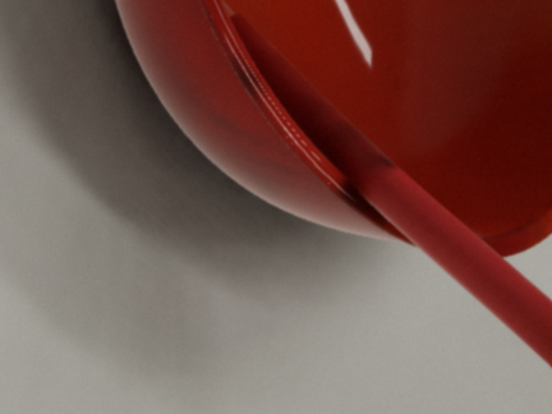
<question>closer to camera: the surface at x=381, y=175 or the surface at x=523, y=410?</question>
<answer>surface at x=381, y=175</answer>
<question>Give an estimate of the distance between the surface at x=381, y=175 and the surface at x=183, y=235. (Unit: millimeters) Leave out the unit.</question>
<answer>64</answer>
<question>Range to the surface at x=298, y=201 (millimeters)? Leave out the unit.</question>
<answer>415</answer>
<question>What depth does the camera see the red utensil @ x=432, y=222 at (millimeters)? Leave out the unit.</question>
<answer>379</answer>
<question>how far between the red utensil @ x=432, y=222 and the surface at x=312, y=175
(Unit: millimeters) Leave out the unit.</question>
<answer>32</answer>
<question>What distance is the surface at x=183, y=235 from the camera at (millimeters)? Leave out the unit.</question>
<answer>434</answer>
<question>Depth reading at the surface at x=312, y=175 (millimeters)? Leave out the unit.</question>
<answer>397</answer>
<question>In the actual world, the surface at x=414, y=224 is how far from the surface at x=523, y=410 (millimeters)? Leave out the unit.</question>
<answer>149</answer>
